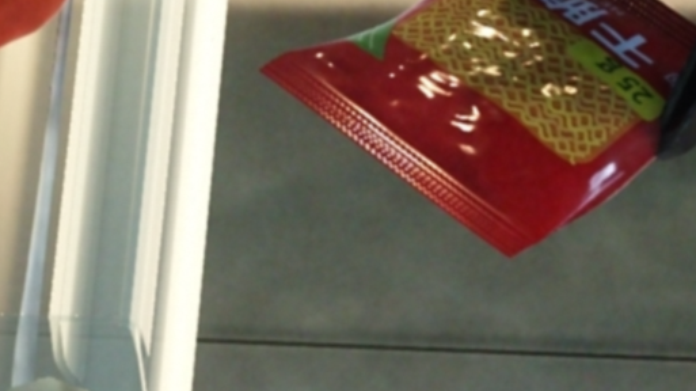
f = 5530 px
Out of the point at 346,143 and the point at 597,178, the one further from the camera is the point at 346,143.
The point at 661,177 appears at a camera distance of 9 feet.
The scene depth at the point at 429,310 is 9 feet.
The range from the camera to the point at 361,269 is 9 feet.
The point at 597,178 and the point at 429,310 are 4 feet apart.
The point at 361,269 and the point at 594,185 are 4 feet apart.
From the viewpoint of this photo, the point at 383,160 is 5 feet away.
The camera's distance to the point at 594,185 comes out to 5 feet.
